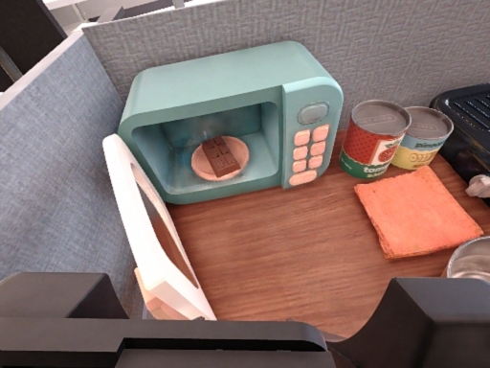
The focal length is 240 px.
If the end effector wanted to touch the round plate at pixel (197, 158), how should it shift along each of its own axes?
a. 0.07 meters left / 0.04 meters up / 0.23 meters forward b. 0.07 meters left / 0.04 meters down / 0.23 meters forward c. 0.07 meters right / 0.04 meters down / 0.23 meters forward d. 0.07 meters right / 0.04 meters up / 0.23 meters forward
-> a
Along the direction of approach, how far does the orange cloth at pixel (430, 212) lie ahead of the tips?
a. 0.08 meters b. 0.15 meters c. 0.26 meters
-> b
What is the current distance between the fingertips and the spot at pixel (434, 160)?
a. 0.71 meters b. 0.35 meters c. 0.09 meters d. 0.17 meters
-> b
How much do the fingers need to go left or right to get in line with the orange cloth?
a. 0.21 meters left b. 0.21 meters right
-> b
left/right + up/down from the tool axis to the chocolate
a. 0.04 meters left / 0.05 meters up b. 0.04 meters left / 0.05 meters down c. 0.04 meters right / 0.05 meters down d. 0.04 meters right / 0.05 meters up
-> a
